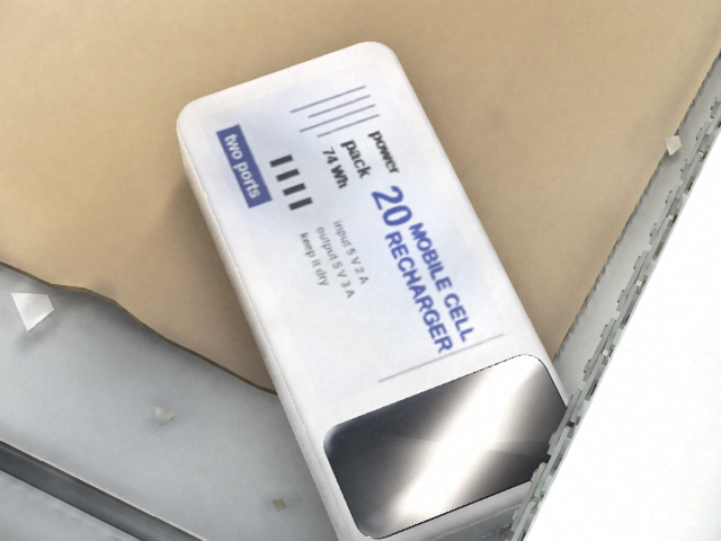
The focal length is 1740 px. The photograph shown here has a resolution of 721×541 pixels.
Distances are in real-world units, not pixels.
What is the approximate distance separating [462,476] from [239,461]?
0.234ft

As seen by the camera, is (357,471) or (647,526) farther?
(357,471)

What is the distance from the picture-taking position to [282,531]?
47.1cm

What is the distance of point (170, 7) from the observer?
1.801 ft

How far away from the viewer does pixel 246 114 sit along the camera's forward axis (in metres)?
0.49

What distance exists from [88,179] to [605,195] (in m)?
0.15

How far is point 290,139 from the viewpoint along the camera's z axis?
0.49 m

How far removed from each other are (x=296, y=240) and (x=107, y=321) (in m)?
0.07

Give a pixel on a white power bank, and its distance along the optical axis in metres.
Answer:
(365, 375), 0.456 metres

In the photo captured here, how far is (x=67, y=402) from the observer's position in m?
0.49

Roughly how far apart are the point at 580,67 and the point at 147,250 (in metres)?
0.14

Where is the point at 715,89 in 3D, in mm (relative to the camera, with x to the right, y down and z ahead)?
(110, -56, 535)

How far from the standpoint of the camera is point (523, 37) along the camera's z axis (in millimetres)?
541

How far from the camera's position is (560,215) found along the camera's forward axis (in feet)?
1.68

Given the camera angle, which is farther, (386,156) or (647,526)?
(386,156)

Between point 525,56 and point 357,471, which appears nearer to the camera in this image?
point 357,471

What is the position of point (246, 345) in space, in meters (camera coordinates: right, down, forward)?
(-0.032, 0.021, 0.493)

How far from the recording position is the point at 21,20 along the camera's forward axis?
1.796 ft
